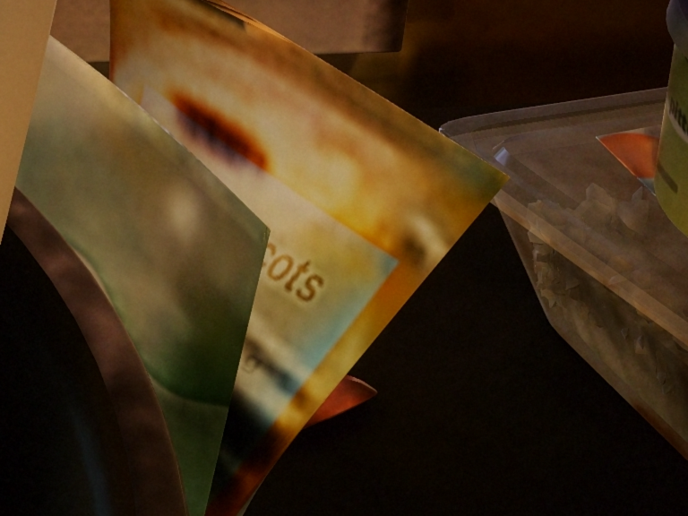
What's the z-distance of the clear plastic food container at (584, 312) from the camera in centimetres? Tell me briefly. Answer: About 75 cm from the camera.
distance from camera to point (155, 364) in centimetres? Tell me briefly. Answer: Depth: 49 cm.
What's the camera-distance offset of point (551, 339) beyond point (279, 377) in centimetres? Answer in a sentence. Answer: It's 23 cm farther away.
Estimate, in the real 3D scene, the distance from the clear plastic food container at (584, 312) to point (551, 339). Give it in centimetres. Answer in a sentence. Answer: I get 3 cm.
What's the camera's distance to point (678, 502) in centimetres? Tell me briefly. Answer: Maybe 73 cm.
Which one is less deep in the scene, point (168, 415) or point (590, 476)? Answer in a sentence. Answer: Point (168, 415) is closest.
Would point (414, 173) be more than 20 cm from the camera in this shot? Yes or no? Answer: yes
